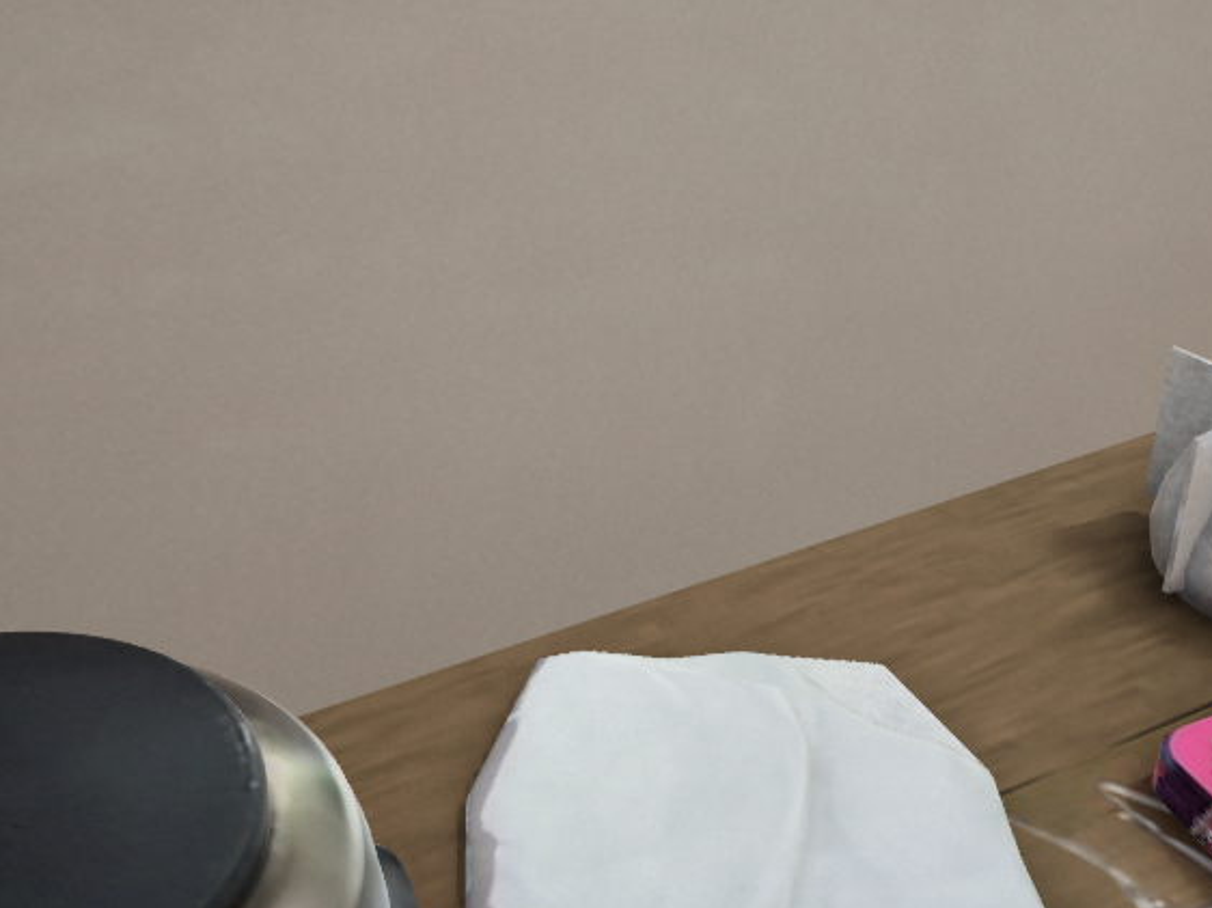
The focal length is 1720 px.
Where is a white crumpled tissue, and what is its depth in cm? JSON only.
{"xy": [667, 896], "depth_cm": 37.2}
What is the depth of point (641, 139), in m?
0.758
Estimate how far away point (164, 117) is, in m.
0.642
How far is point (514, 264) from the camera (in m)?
0.755
